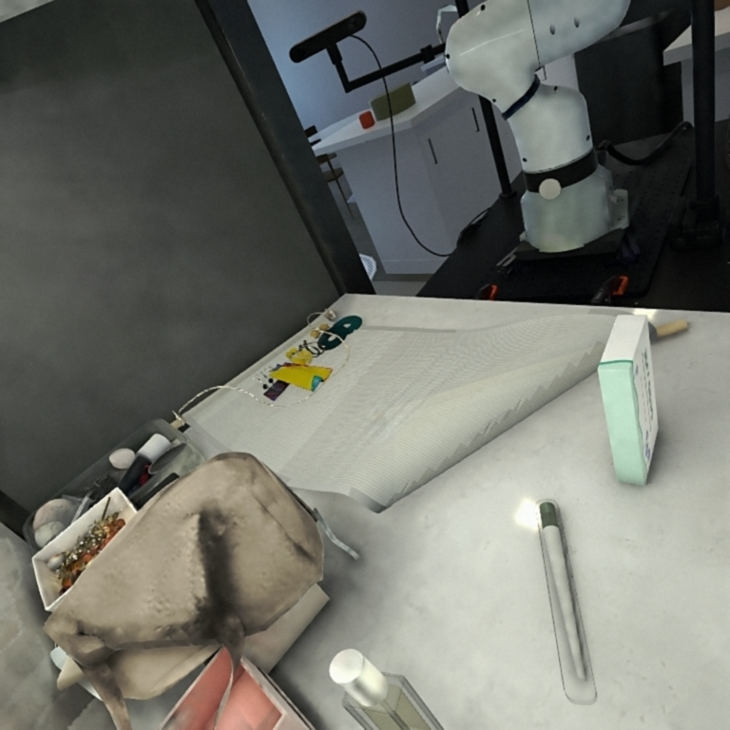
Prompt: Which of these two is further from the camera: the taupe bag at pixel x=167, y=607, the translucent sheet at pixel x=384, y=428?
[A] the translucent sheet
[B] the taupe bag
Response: [A] the translucent sheet

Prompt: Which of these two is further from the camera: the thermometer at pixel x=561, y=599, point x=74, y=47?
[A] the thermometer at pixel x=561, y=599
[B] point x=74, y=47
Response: [B] point x=74, y=47

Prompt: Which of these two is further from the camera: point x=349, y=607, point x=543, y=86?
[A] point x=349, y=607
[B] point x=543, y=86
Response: [B] point x=543, y=86

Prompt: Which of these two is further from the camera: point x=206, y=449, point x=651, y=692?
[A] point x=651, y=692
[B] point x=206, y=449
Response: [B] point x=206, y=449

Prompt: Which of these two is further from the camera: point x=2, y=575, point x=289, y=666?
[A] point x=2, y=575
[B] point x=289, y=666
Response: [A] point x=2, y=575

